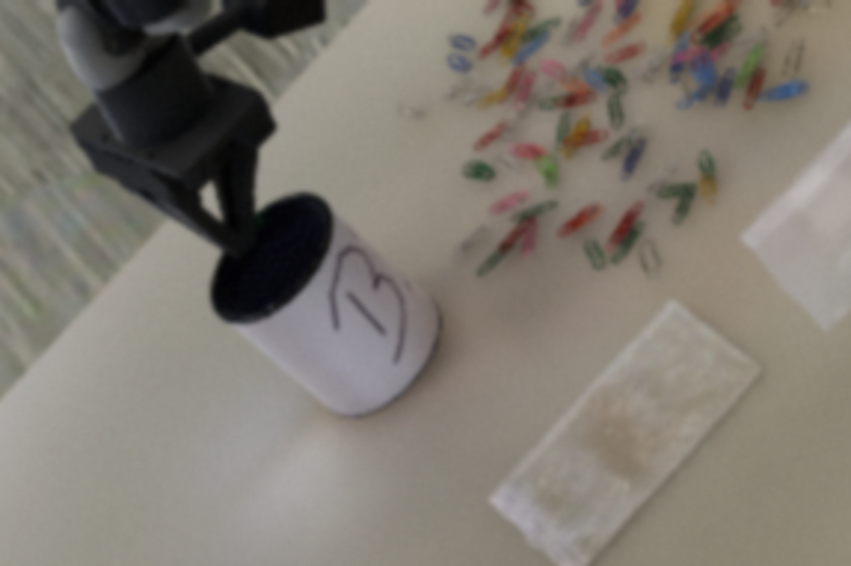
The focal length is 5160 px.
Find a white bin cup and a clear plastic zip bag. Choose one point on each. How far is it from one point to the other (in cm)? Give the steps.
White bin cup: pixel (324, 309), depth: about 277.9 cm
Clear plastic zip bag: pixel (650, 437), depth: about 265.4 cm
Offset in the image plane: about 17.9 cm
Depth offset = 277.9 - 265.4 = 12.5 cm
Total distance = sqrt(offset in the image plane^2 + depth offset^2) = sqrt(17.9^2 + 12.5^2) = 21.8 cm
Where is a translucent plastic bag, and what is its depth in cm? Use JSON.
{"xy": [813, 214], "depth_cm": 262.3}
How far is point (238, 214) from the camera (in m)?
2.780
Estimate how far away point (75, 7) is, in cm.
263.7
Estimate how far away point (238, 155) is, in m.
2.743
